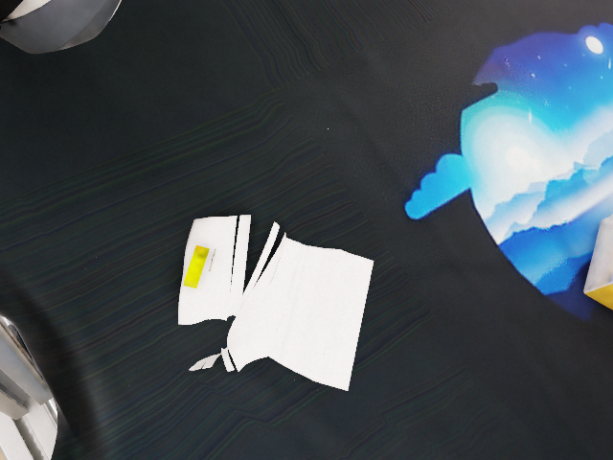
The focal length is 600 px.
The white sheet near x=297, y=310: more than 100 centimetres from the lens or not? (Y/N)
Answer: N.
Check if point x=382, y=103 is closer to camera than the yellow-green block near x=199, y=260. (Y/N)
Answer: N.
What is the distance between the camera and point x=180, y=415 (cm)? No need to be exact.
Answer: 47
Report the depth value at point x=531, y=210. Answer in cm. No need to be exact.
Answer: 62
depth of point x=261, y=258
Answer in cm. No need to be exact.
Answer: 51
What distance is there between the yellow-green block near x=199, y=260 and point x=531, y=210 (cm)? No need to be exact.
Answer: 34
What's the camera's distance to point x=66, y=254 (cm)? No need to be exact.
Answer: 49
